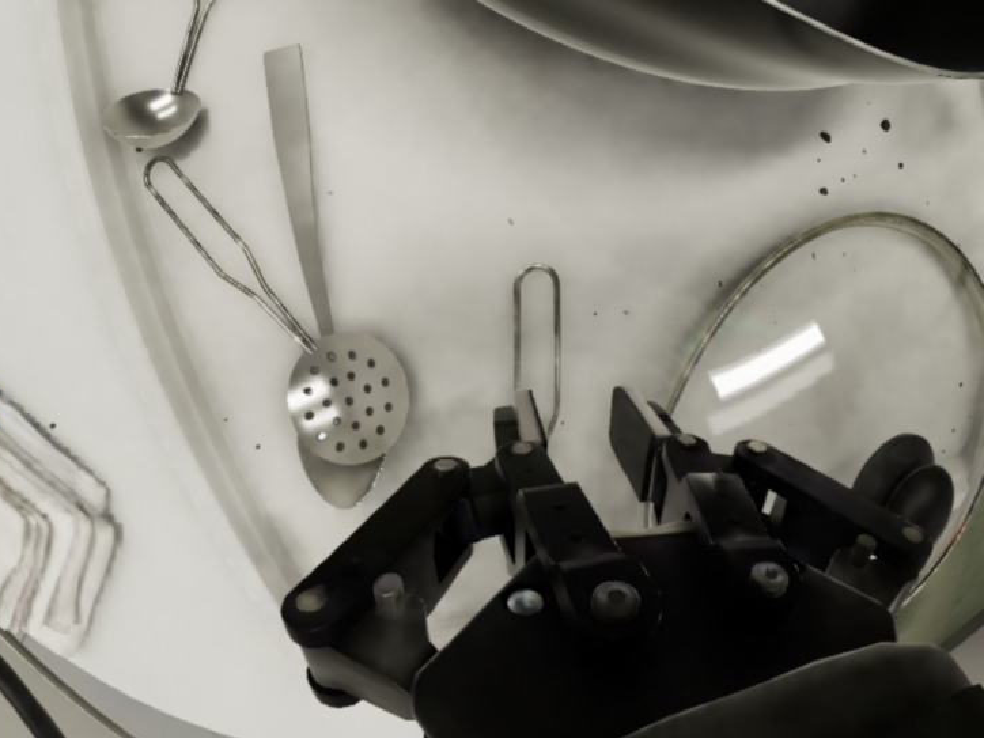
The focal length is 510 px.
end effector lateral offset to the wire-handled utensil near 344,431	Left: 8.1 cm.
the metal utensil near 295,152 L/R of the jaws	Left.
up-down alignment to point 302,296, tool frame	Up: 3.4 cm.
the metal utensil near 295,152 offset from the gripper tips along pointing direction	2.7 cm.
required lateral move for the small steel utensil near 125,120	Left.
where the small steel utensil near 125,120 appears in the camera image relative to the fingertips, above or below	Above.
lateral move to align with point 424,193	Left: 5.0 cm.
